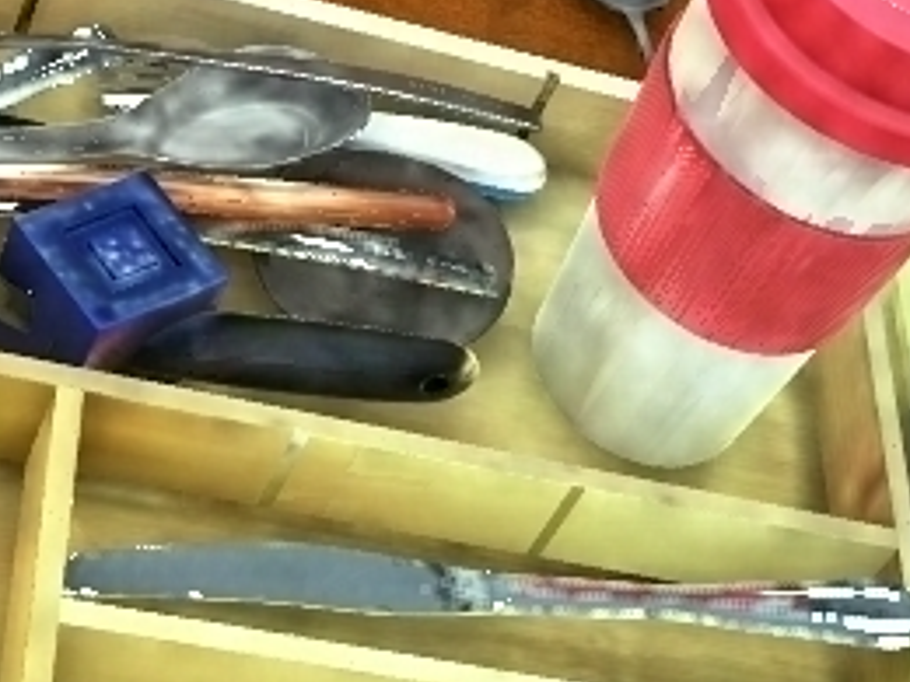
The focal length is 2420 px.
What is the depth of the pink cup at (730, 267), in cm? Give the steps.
Physical size ≈ 7.5 cm
Edges: (599, 177), (834, 338)
Apparent size = √((834 - 599)² + (338 - 177)²) = 285 px
Depth = focal length · physical size / apparent size = 2420 · 7.5 / 285 = 63.7 cm
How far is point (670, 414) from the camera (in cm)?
66.3
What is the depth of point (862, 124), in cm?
56.0
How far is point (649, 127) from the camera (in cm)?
61.3
